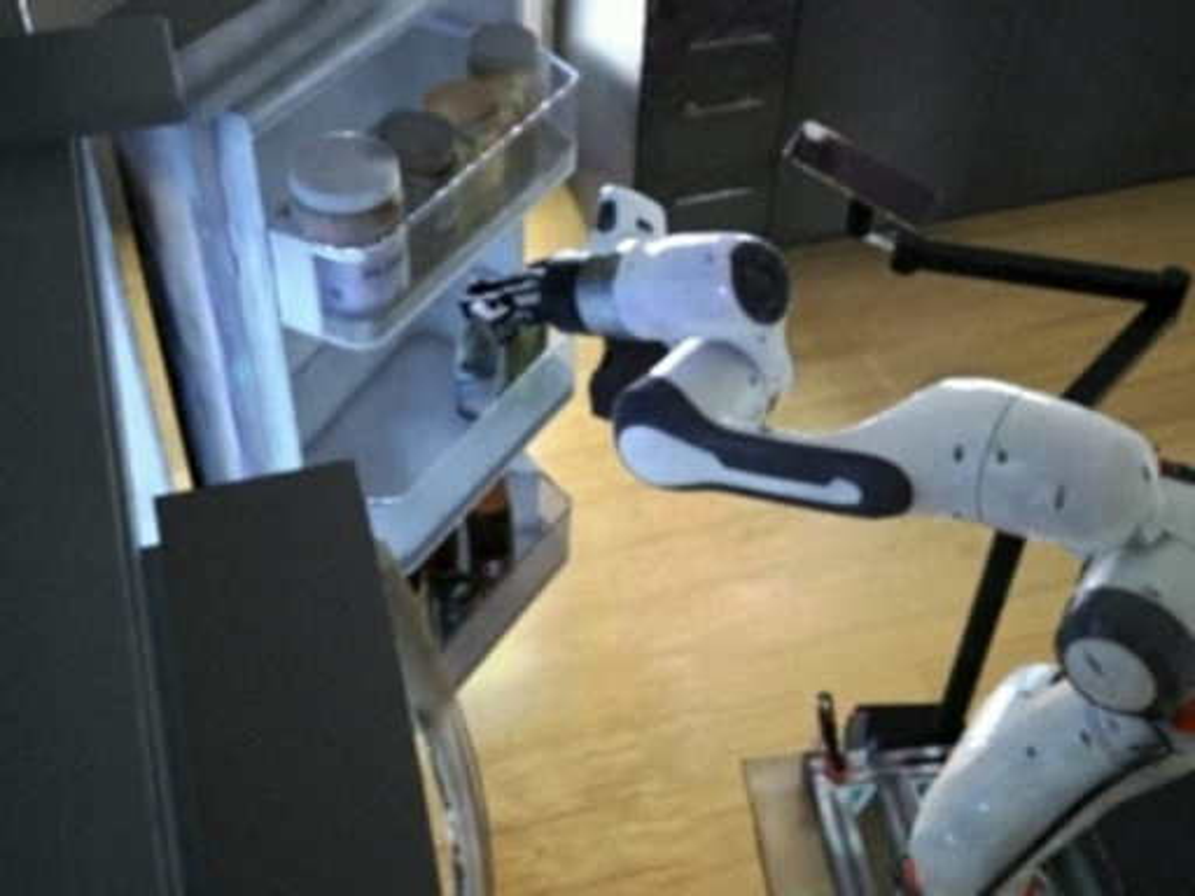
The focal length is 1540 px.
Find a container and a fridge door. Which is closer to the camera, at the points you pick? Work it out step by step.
Container: at (337, 227), depth: about 118.3 cm
Fridge door: at (299, 633), depth: about 73.8 cm
Depths: 73.8 < 118.3
Answer: fridge door
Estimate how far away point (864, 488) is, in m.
1.171
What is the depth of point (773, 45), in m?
3.246
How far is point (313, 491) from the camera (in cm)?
80.2
